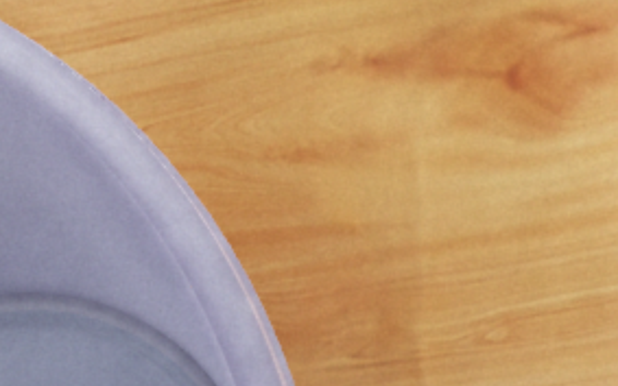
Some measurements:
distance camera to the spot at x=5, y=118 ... 9.0 inches
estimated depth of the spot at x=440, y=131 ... 18.4 inches
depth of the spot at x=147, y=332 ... 17.6 inches
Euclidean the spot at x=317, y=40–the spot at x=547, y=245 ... 5.2 inches
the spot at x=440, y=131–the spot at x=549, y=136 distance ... 1.8 inches
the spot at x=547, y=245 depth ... 17.9 inches
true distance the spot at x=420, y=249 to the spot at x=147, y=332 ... 4.7 inches
